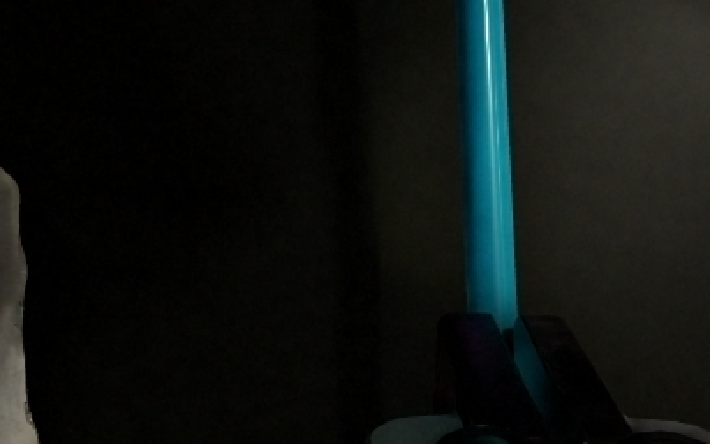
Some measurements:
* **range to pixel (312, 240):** 8 inches
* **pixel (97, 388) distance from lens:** 8 inches
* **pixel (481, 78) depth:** 7 inches
